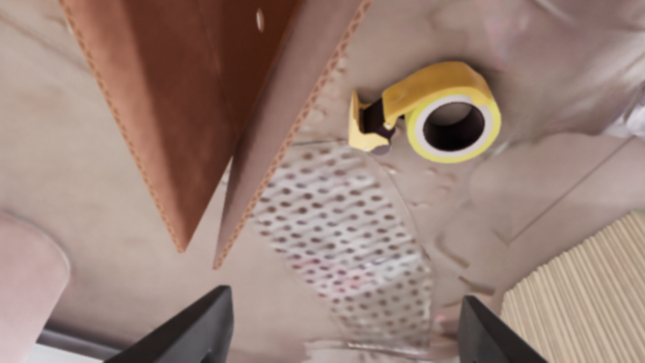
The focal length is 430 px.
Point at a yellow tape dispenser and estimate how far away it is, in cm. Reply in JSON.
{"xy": [422, 94], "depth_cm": 46.2}
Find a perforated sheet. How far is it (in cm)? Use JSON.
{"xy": [323, 234], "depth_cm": 67.1}
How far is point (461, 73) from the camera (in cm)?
47.0
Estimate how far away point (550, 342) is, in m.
0.642
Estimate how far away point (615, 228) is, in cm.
65.0
